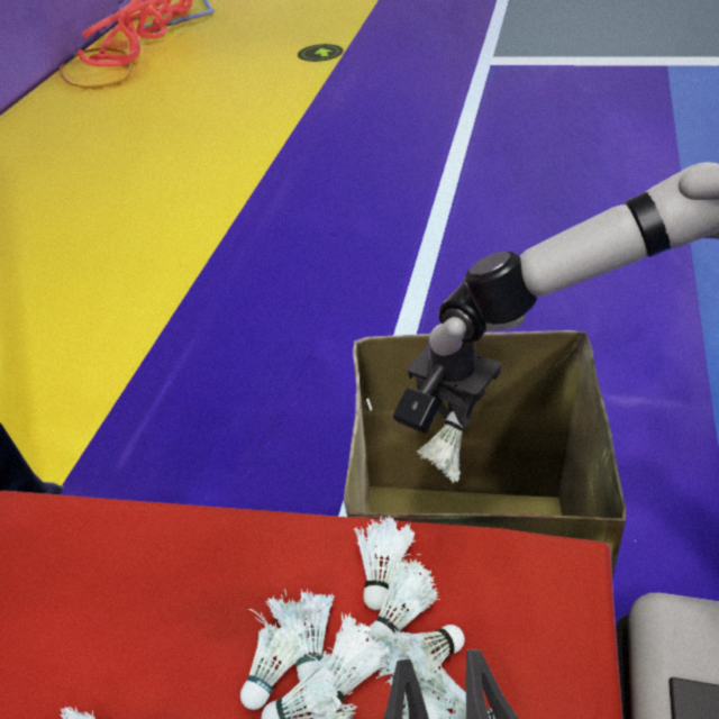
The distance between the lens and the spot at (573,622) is 75.1cm.
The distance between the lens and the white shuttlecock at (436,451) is 97.1cm.
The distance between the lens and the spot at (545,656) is 72.8cm.
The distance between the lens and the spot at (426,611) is 77.3cm.
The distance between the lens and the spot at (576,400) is 120.5cm.
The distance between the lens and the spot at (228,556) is 84.3cm.
